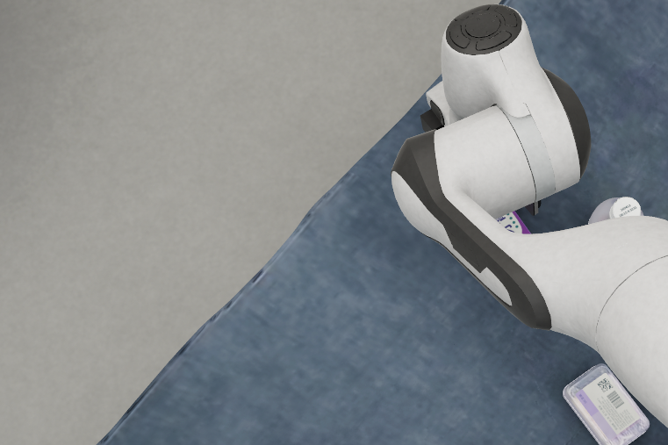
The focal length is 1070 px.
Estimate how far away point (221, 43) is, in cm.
220.0
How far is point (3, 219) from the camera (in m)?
2.117
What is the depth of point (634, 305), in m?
0.737
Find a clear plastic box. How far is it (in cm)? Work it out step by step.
Location: (606, 413)
Edges: (582, 375), (631, 441)
Size in pixels = √((631 − 582)² + (441 − 375)²) = 82 px
True size ≈ 9.4 cm
Distance = focal length × true size ÷ size in pixels = 1070 × 9.4 ÷ 82 = 122.7 cm
